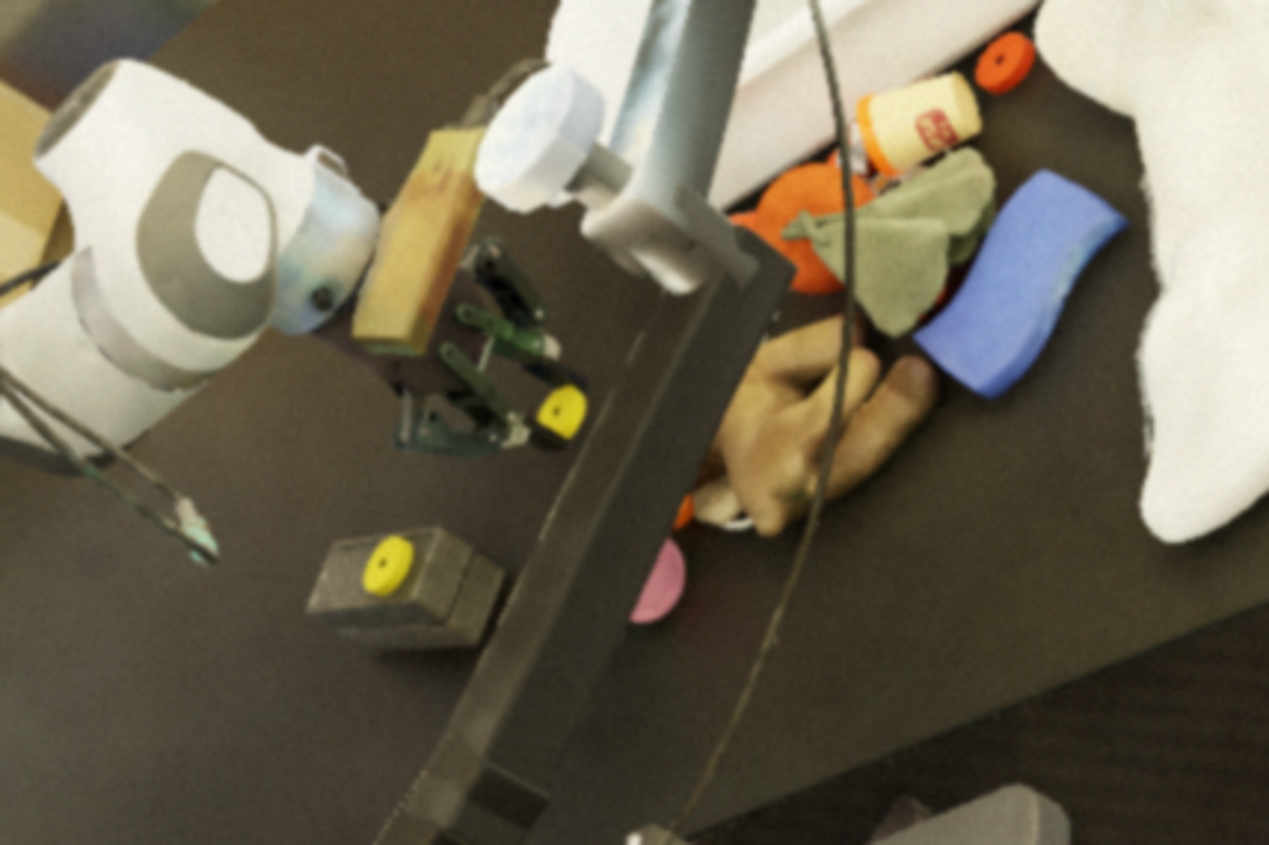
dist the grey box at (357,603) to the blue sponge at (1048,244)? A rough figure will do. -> Approximately 0.5 m
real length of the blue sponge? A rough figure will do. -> Approximately 0.1 m
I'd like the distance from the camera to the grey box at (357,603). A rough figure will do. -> Approximately 1.5 m
